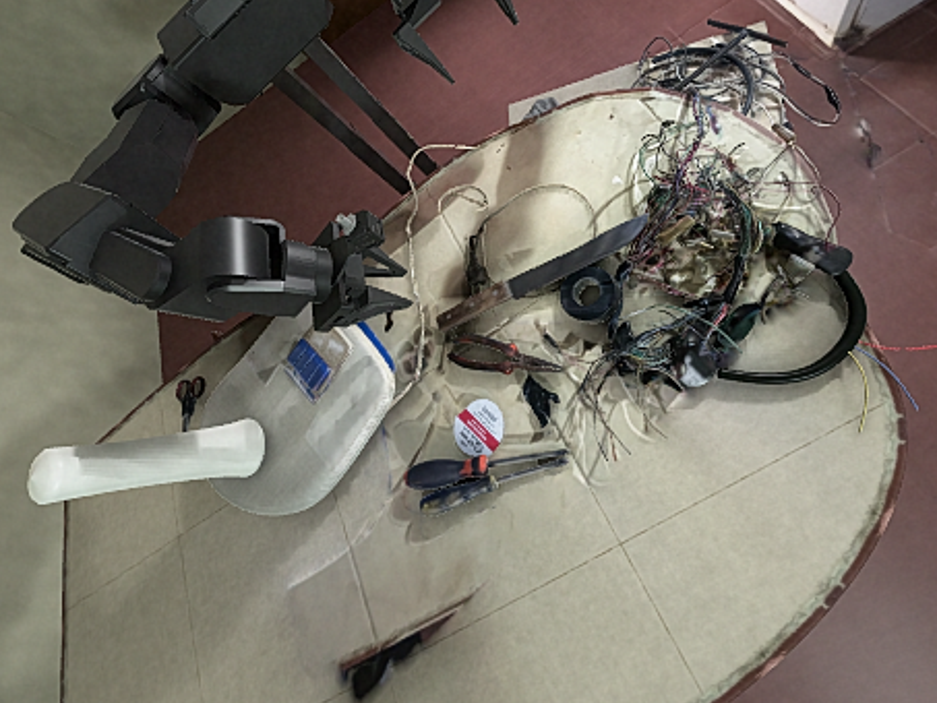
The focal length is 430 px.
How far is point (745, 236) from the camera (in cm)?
48.3
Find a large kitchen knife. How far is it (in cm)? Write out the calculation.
Pixel: (631, 232)
Edges: (438, 324), (645, 225)
Apparent size = √((645 - 438)² + (324 - 225)²) = 229 px
Real size ≈ 30.5 cm
Depth = focal length × real size / apparent size = 430 × 30.5 / 229 = 57.3 cm
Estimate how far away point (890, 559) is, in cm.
121.4
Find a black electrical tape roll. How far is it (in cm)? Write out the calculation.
Pixel: (567, 298)
Edges: (558, 294), (620, 294)
Apparent size = 620 - 558 = 62 px
Real size ≈ 7.9 cm
Depth = focal length × real size / apparent size = 430 × 7.9 / 62 = 54.8 cm
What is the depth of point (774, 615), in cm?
41.1
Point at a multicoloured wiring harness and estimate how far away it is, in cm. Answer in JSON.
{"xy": [815, 253], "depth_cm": 46.0}
